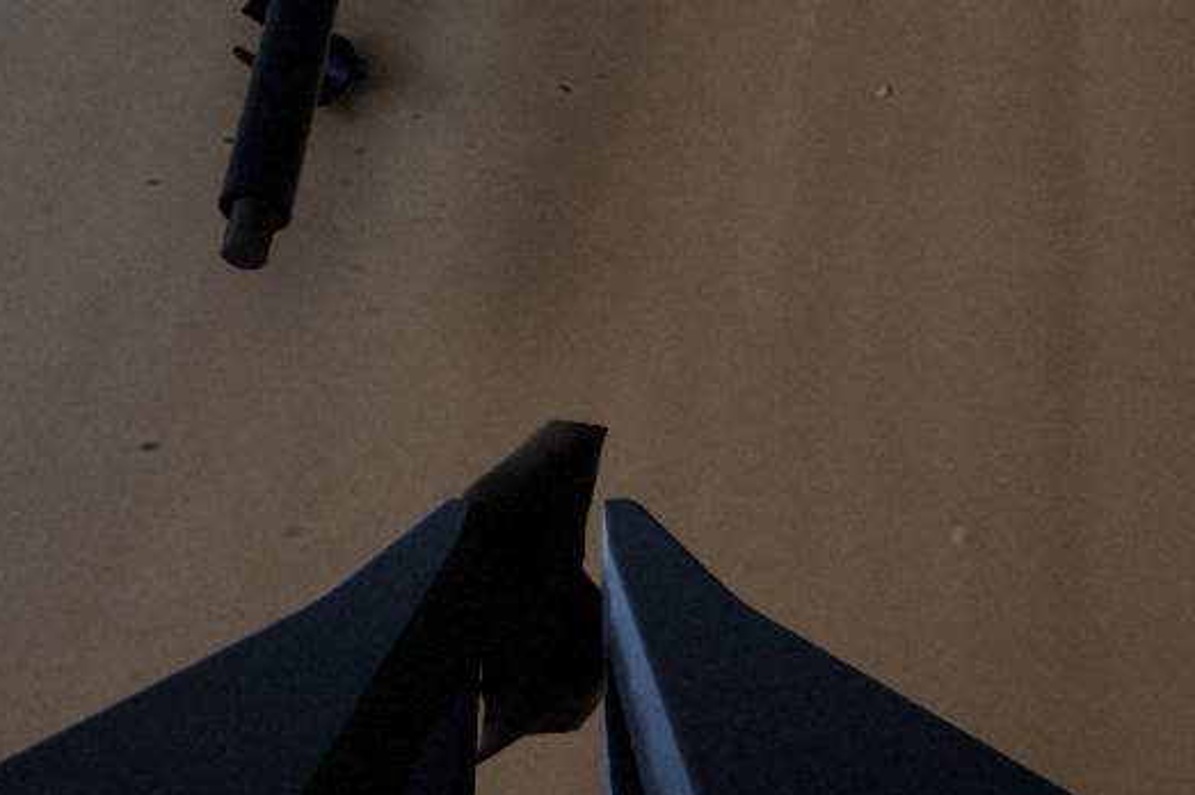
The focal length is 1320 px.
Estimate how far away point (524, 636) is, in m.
0.117
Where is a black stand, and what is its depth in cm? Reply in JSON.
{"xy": [273, 158], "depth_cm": 27.0}
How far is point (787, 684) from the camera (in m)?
0.068
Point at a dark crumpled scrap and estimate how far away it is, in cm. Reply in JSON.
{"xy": [528, 590], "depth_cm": 11.8}
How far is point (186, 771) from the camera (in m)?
0.057
